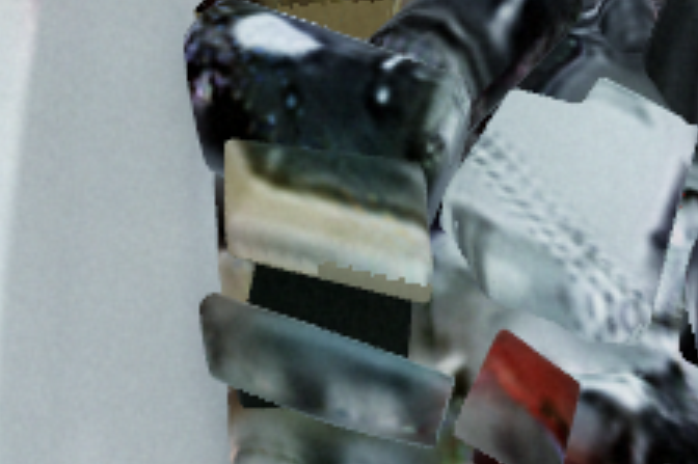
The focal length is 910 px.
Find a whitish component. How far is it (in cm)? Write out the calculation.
Pixel: (553, 244)
Opposite edges: (467, 155), (669, 240)
Span in pixels = √((669 - 467)² + (240 - 155)²) = 219 px
Physical span ≈ 2.8 cm
Distance from the camera = focal length × physical span / span in pixels = 910 × 2.8 / 219 = 11.6 cm
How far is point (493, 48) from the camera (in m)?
0.13
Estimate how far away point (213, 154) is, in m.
0.12
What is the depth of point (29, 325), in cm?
4.5
